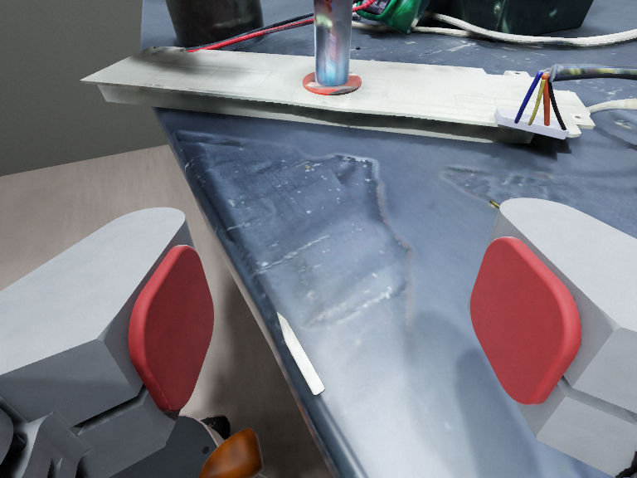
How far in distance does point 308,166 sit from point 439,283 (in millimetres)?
106

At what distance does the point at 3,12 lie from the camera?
122.3 cm

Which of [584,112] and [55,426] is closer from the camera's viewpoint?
[55,426]

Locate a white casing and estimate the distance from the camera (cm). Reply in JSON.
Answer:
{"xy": [492, 97], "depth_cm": 20.8}

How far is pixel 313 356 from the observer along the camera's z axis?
11.2cm

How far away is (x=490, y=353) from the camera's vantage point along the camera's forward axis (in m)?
0.075

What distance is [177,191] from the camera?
1523 mm

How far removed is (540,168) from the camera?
187mm

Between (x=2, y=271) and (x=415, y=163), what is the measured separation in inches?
65.99

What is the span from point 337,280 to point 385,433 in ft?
0.195

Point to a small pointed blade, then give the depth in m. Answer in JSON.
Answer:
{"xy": [298, 358], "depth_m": 0.110}

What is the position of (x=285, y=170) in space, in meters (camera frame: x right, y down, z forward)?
(-0.020, -0.043, 0.189)

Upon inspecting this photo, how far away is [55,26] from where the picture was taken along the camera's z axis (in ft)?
4.267

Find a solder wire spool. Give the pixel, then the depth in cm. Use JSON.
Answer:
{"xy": [332, 43], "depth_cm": 19.7}

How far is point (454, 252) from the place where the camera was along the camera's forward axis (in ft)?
0.472

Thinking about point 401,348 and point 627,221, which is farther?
point 627,221

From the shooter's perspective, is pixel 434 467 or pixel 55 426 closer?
pixel 55 426

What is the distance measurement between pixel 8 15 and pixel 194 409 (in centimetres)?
170.8

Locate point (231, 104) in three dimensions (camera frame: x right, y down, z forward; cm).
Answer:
(-6.6, -10.2, 23.1)

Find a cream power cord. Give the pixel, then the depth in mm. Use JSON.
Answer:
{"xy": [453, 31], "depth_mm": 356}

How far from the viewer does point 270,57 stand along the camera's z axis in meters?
0.265
